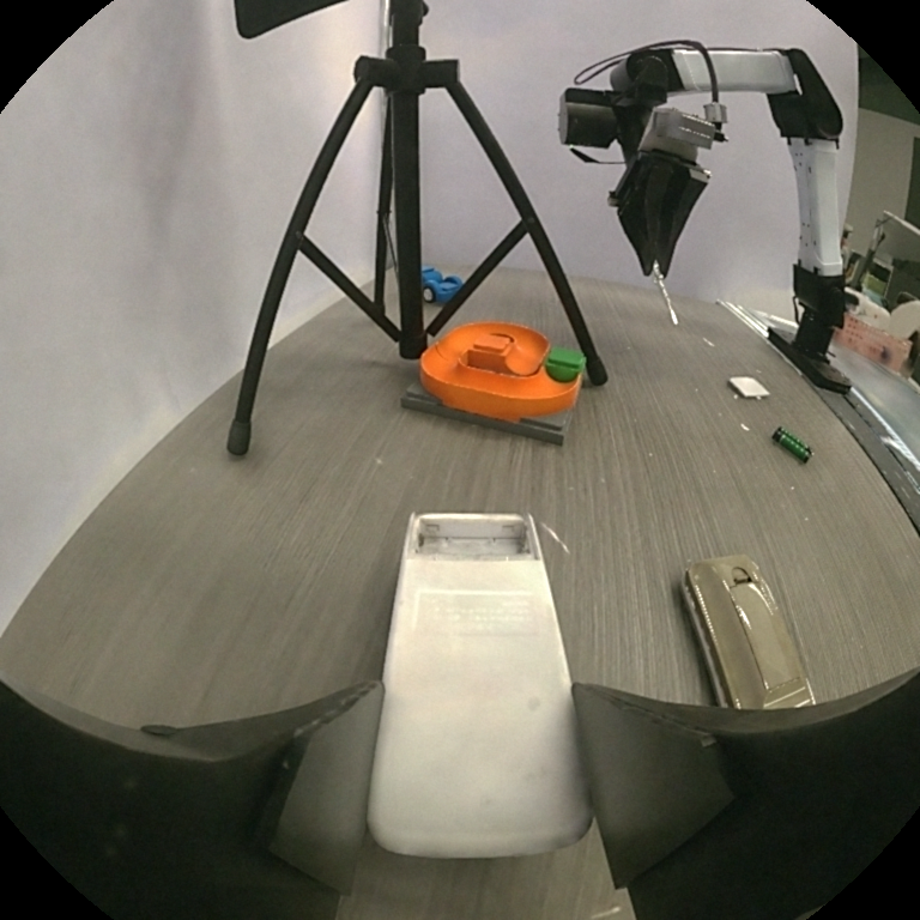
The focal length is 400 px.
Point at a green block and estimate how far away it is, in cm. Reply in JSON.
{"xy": [556, 359], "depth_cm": 30.4}
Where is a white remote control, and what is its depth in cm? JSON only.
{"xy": [477, 653], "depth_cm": 10.7}
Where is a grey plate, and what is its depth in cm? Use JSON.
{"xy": [434, 404], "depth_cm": 29.4}
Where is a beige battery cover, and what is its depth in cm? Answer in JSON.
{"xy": [745, 603], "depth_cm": 14.4}
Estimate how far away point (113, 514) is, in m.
0.208
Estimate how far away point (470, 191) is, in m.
0.681
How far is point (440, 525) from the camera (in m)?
0.169
